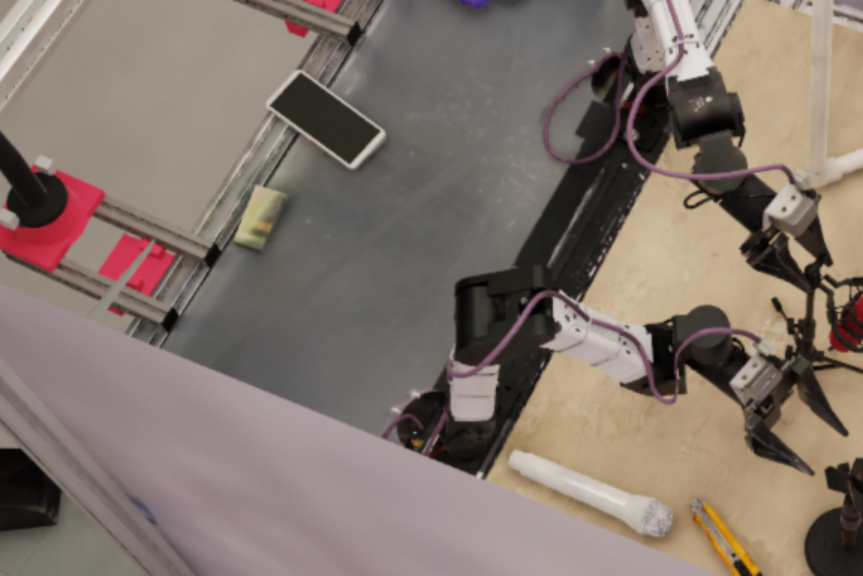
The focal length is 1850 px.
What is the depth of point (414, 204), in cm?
271.2
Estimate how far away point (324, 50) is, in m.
2.865
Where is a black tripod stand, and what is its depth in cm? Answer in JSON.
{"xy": [809, 330], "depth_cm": 238.7}
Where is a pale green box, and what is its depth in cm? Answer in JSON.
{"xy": [258, 224], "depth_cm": 270.2}
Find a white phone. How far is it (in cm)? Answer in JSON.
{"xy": [294, 110], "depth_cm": 280.2}
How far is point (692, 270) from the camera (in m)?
2.620
